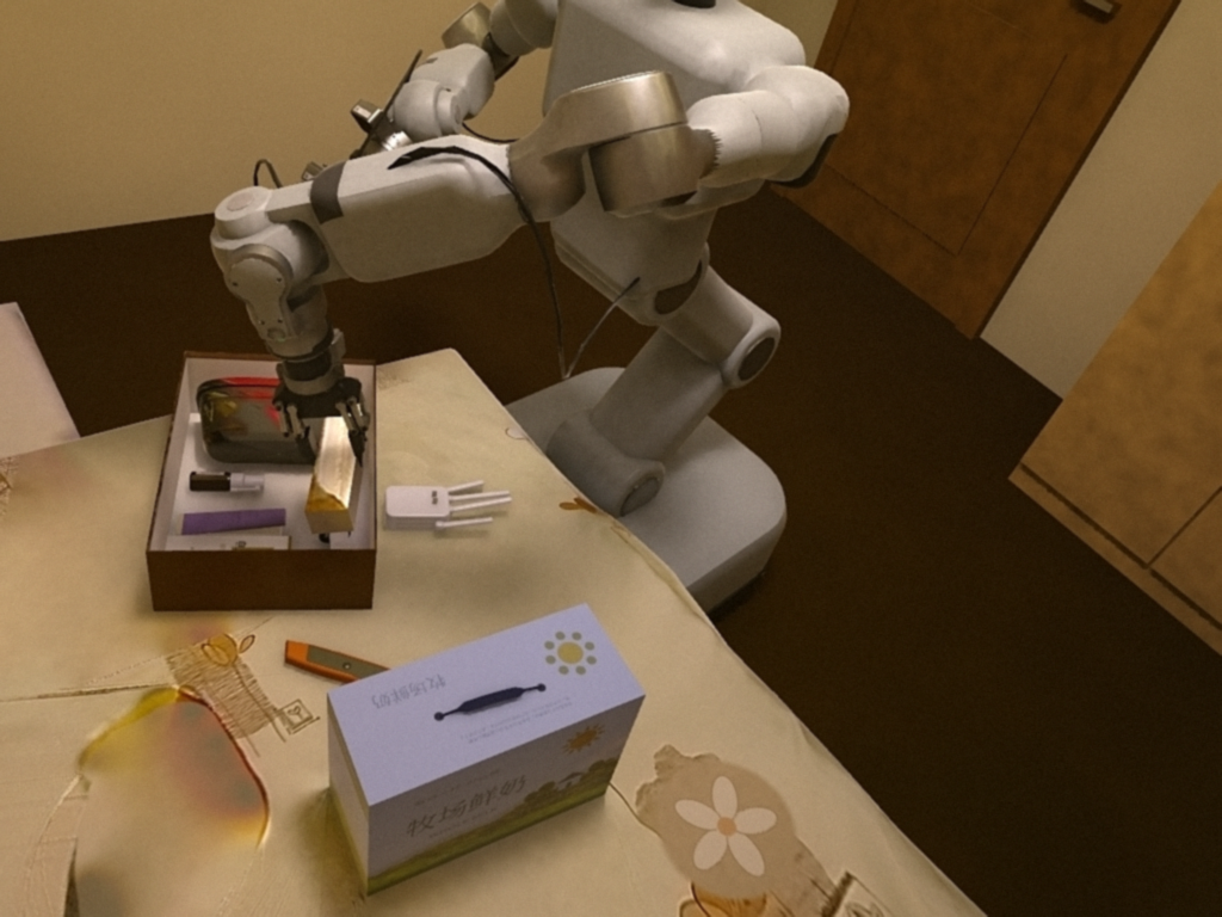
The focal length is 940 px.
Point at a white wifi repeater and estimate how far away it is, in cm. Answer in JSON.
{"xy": [407, 505], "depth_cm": 124.8}
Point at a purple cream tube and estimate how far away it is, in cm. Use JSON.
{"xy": [213, 519], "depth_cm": 115.3}
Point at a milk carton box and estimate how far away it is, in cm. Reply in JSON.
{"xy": [514, 724], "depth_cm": 86.0}
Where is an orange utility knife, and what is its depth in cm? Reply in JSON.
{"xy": [334, 671], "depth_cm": 106.6}
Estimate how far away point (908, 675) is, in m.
1.989
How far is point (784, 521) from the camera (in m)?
1.935
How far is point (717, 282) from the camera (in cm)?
151.2
